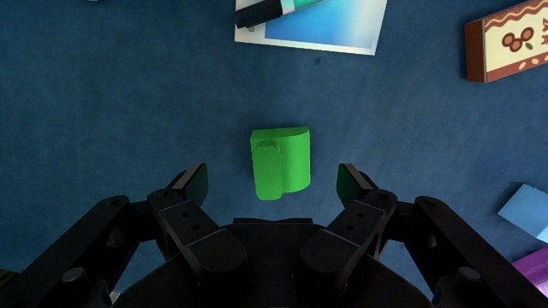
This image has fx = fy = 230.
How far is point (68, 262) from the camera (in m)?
0.07
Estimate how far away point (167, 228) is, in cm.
7.9
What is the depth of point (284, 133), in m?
0.24
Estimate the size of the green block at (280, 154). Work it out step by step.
Real span ≈ 7.0 cm
Opposite edges: (279, 128), (283, 192)
Apparent span = √((283 - 279)² + (192 - 128)²) = 64 px
